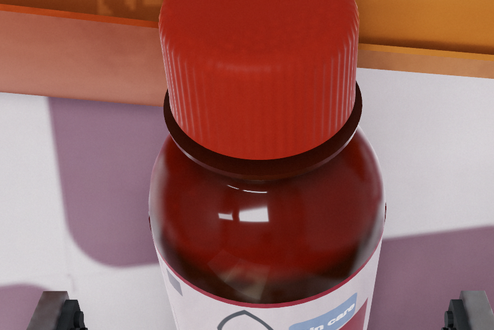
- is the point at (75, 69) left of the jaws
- Yes
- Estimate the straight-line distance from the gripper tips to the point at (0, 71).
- About 0.084 m.
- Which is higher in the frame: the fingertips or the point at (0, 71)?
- In the frame, the point at (0, 71) appears higher than the fingertips.
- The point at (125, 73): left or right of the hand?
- From what I can see, left.
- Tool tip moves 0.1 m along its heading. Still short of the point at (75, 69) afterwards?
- No
